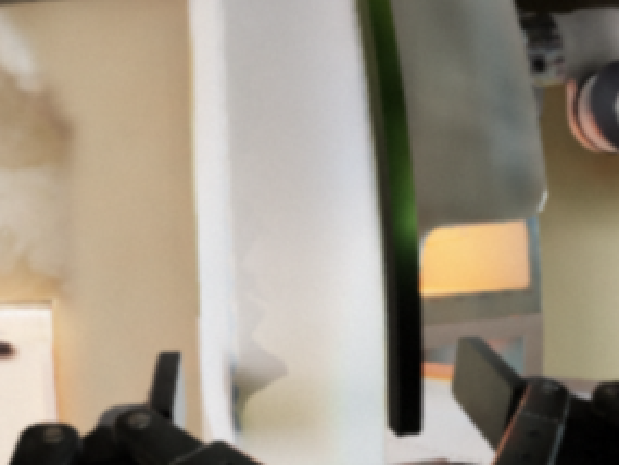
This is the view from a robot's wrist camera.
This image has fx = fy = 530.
Depth of the spot at pixel (226, 283) from the viewer?
(a) 69 mm
(b) 147 mm
(c) 314 mm
b
How much farther than the spot at pixel (55, 444) is the white fridge door seen at (420, 90) from the camera?
(a) 56 mm
(b) 266 mm
(c) 122 mm
(d) 580 mm
c
What's the distance from my viewpoint to the spot at pixel (398, 327)?
(a) 84 mm
(b) 166 mm
(c) 43 mm
b
depth from camera for the spot at pixel (476, 418)
(a) 508 mm
(b) 147 mm
(c) 944 mm
(d) 273 mm
b
What's the range from the camera to the spot at pixel (346, 446)?
(a) 97 mm
(b) 146 mm
(c) 64 mm
(d) 42 mm
b
distance camera the spot at pixel (250, 216)
(a) 92 mm
(b) 148 mm
b
